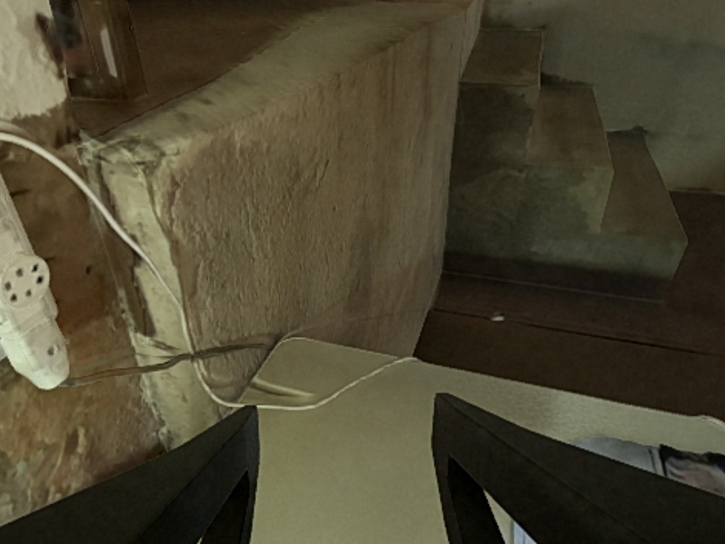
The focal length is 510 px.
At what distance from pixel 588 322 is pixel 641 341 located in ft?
0.562

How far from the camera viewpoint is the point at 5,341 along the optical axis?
288mm

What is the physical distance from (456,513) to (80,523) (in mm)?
67

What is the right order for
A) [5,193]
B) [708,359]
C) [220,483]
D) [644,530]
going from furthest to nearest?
[708,359] > [5,193] > [220,483] > [644,530]

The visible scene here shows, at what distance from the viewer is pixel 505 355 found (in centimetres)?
173.6

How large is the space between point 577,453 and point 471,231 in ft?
6.672

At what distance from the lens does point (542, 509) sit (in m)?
0.060

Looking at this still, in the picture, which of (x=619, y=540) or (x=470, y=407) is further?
(x=470, y=407)

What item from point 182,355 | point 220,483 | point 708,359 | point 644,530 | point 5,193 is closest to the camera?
point 644,530

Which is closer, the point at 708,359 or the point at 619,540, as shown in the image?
the point at 619,540

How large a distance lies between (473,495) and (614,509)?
0.051 metres

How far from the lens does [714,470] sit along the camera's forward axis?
1.455 feet

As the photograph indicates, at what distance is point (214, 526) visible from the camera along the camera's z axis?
9.1cm

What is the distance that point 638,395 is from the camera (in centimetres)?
158.5

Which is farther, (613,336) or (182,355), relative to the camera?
(613,336)

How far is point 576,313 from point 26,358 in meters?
1.923

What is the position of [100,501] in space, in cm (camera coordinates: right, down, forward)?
(-3.0, 2.6, 5.5)

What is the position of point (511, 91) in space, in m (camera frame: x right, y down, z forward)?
(0.495, -0.600, 1.742)

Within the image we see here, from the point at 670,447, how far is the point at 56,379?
0.501 metres

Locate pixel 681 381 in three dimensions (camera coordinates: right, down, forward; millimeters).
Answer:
(988, 343, 1638)

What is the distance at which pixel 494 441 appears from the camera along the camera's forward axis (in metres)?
0.074

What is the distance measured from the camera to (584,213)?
6.222 feet

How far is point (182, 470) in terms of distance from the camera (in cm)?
6.5
